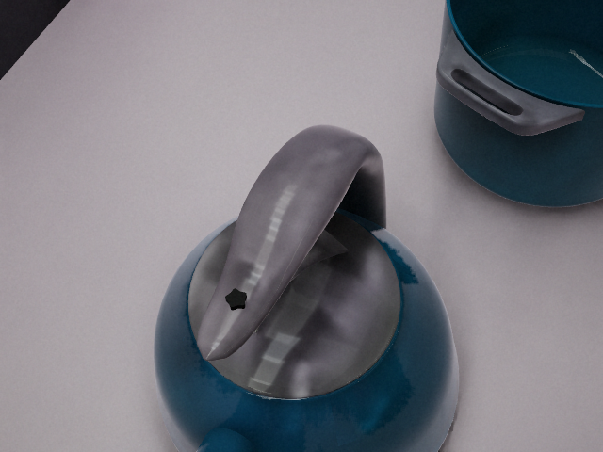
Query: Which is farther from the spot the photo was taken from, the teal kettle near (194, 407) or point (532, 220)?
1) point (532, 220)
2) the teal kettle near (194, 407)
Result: 1
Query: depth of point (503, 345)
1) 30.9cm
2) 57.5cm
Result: 1
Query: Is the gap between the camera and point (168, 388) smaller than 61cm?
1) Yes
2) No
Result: 1
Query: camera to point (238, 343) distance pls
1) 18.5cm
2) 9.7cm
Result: 1
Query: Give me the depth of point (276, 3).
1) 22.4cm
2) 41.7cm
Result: 2
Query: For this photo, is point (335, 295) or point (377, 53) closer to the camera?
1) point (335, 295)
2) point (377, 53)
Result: 1
